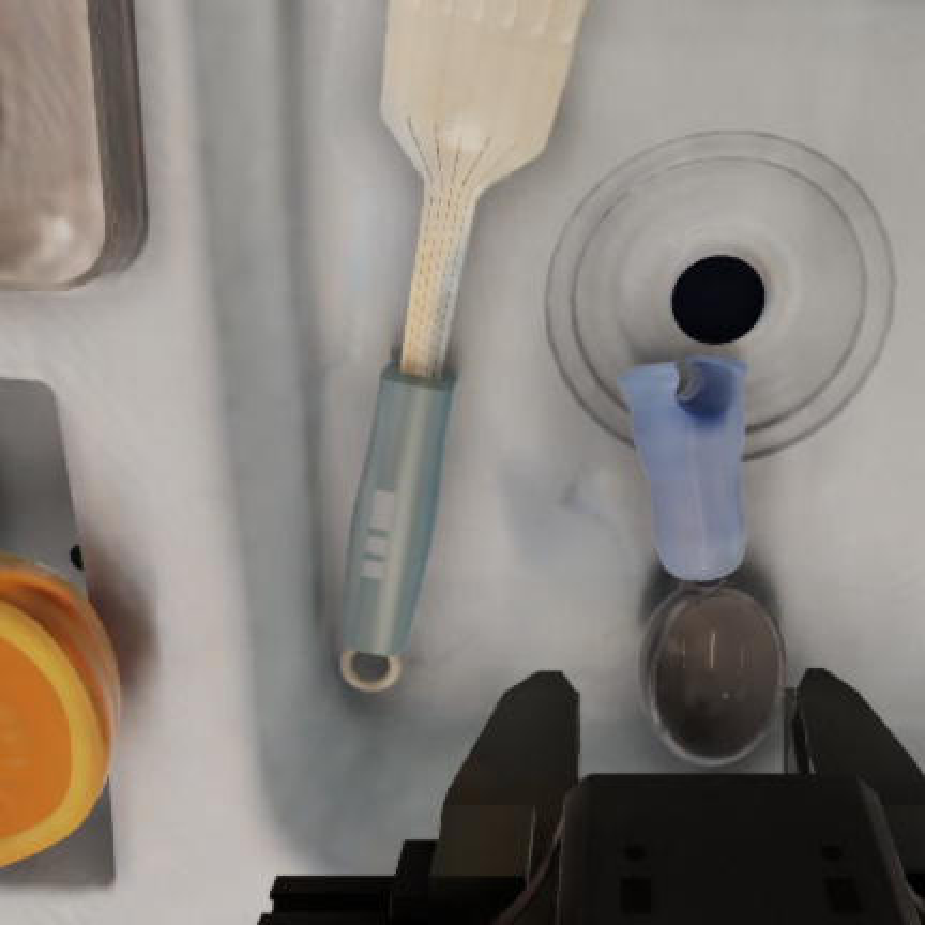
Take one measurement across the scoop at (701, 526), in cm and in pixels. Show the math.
Real span ≈ 8.4 cm
Endpoints: (690, 357), (717, 766)
Span in pixels = sqrt((717 - 690)^2 + (766 - 357)^2) = 410 px
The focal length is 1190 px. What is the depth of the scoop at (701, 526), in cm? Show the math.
Distance = focal length * real span / span in pixels = 1190 * 8.4 / 410 = 24.4 cm
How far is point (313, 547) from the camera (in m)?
0.24
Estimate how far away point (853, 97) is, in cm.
22.4
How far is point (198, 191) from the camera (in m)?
0.17
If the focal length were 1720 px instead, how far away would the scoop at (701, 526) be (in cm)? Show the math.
Distance = focal length * real span / span in pixels = 1720 * 8.4 / 410 = 35.2 cm
